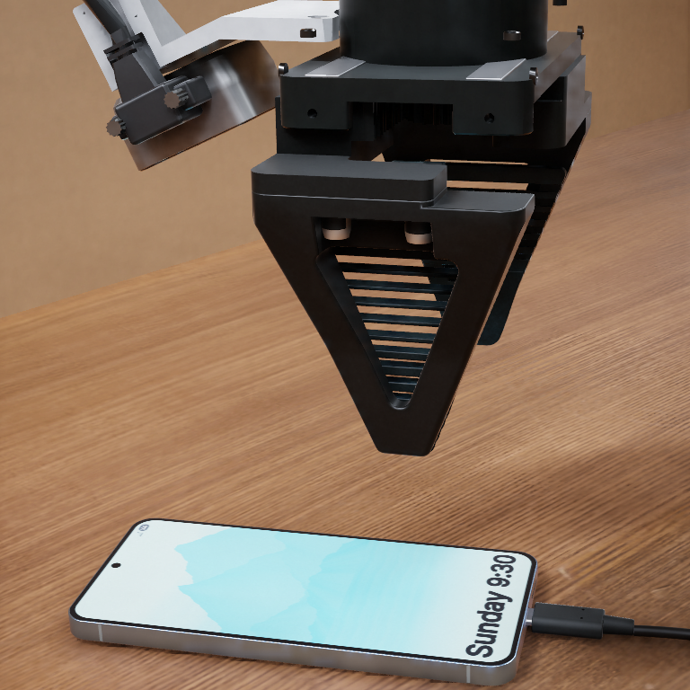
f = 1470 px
<question>quick q: the black charging cable located at (680,634) under 30 centimeters from the cam? (Y/N)</question>
<answer>N</answer>
<question>Estimate the true distance between the black charging plug located at (576,622) and the black charging cable located at (680,634). No need to be exact.</question>
<answer>3 centimeters</answer>
<question>Depth to the black charging plug located at (576,622), please. No need to be exact.</question>
<answer>46 centimeters</answer>
